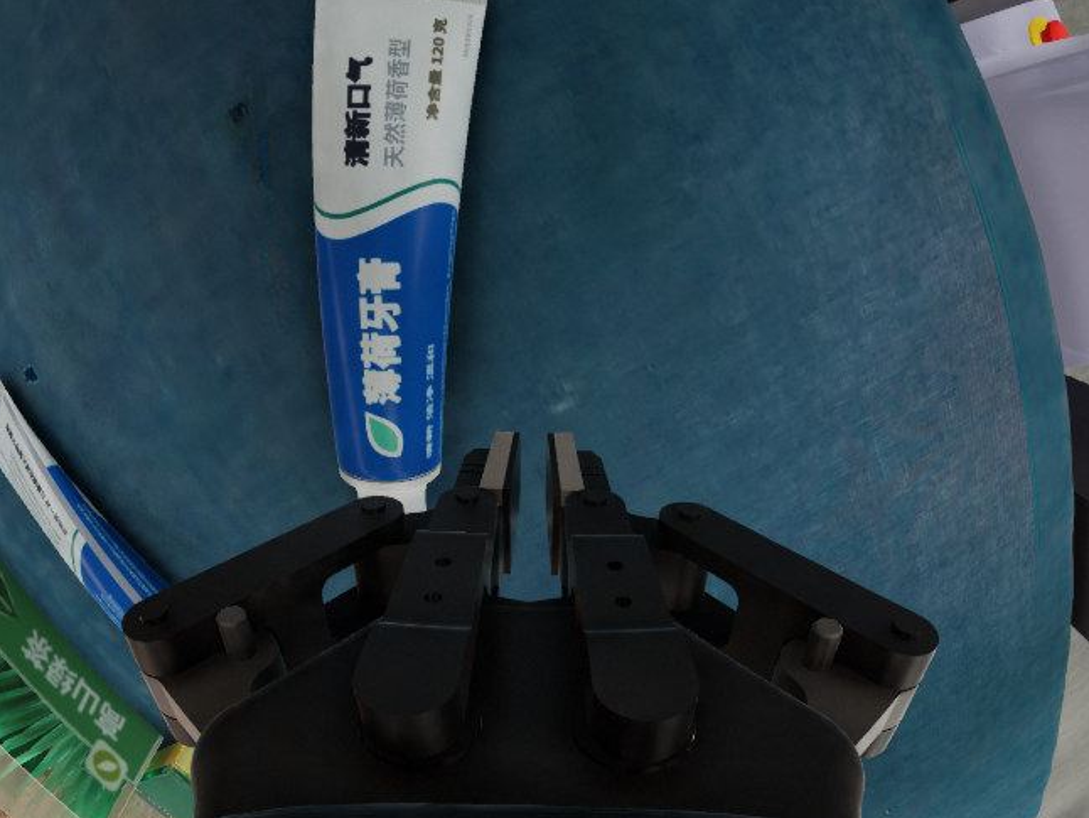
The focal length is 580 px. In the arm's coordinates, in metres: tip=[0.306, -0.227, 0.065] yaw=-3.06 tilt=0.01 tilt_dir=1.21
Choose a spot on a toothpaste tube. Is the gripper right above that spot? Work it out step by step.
Toothpaste tube: at (364, 61)
Going straight down, the gripper lands at: (535, 400)
Error right in the image ~ -0.057 m
Error up in the image ~ 0.117 m
Image right, in the arm's axes = (cos(yaw), sin(yaw)) = (cos(-3.06), sin(-3.06)) = (-0.997, -0.082)
Image up, in the arm's axes = (-sin(yaw), cos(yaw)) = (0.082, -0.997)
Move = error right * image right + error up * image up = -0.057 * (-0.997, -0.082) + 0.117 * (0.082, -0.997) = (0.066, -0.112) m
Goal = tip + move = (0.306, -0.227) + (0.066, -0.112) = (0.372, -0.339) m
Length of the move = sqrt(0.066**2 + (-0.112)**2) = 0.130 m
Lined up (within 0.02 m)? 0.130 >= 0.02, so no
